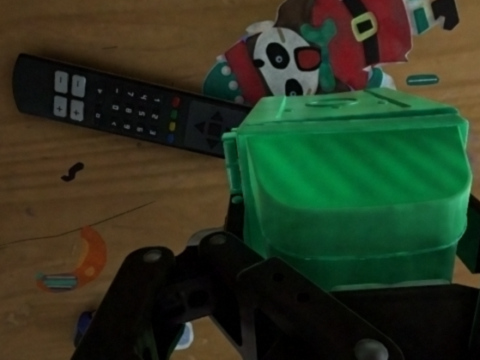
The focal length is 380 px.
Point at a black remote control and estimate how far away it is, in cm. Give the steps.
Location: (104, 96)
Opposite edges: (122, 135), (135, 79)
Size in the image = √((135 - 122)² + (135 - 79)²) = 57 px
Real size ≈ 3.7 cm
Depth = focal length · real size / size in the image = 380 · 3.7 / 57 = 24.7 cm
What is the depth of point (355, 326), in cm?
7.2
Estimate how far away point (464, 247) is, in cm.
13.2
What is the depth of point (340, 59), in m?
0.24
